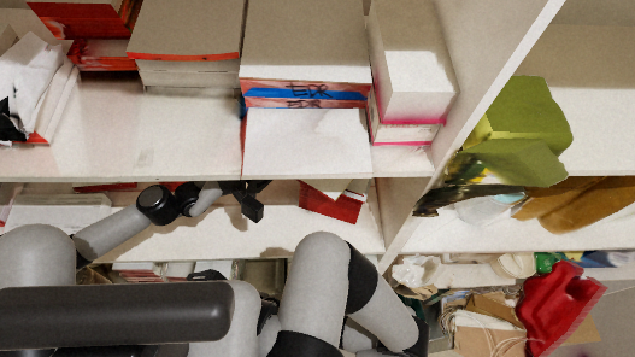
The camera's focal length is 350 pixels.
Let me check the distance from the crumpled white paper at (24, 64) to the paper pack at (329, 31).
~50.4 cm
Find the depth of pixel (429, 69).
~50.5 cm
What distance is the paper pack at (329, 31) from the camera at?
~62.0 cm
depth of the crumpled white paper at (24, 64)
~55.5 cm
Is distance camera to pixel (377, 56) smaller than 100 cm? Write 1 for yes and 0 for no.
1
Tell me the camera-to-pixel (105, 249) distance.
~62.2 cm
